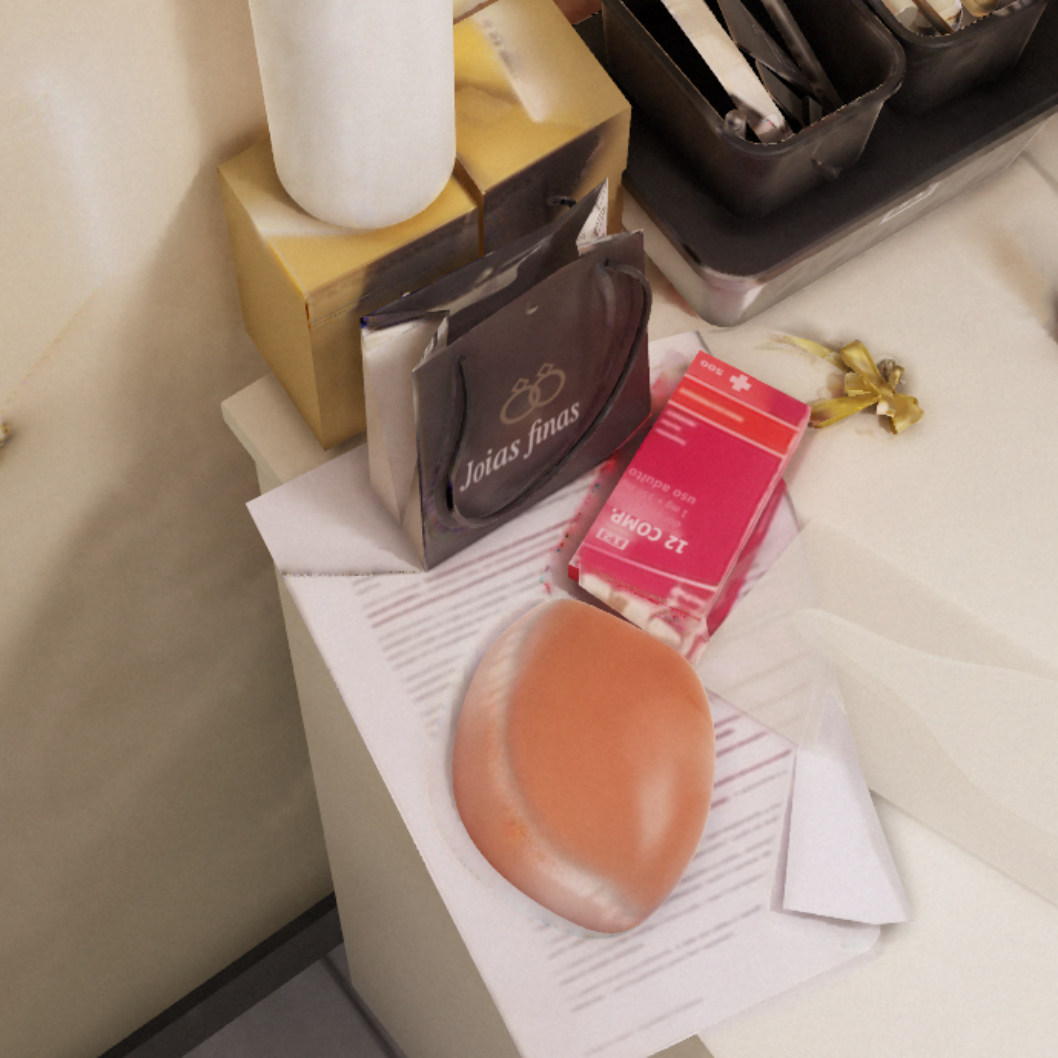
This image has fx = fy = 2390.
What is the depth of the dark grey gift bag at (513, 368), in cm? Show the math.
Real size ≈ 14.0 cm
Endpoints: (368, 462), (648, 282)
Size in pixels = sqrt((648 - 368)^2 + (462 - 282)^2) = 333 px
Distance from the camera = focal length * real size / size in pixels = 2390 * 14.0 / 333 = 100.5 cm
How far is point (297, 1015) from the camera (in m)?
1.857
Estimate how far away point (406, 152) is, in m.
0.907
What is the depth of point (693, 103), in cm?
96.6
